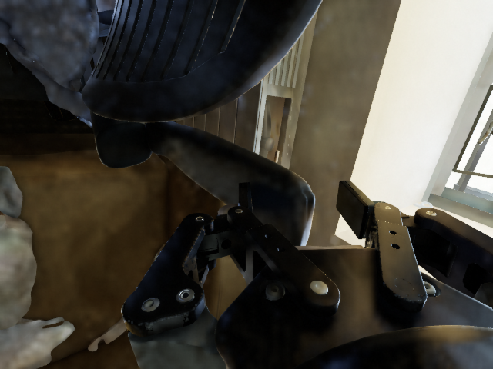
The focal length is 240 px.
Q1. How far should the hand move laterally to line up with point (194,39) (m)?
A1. left: 0.07

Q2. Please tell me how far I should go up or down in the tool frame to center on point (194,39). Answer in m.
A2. up: 0.10

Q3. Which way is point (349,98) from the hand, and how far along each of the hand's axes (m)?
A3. right: 0.17, up: 0.04 and forward: 0.34

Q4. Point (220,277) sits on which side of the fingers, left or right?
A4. left

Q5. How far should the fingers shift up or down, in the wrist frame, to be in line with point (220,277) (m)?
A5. down: 0.29

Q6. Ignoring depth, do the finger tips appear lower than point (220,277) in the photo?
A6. no

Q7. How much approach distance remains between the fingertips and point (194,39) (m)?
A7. 0.05

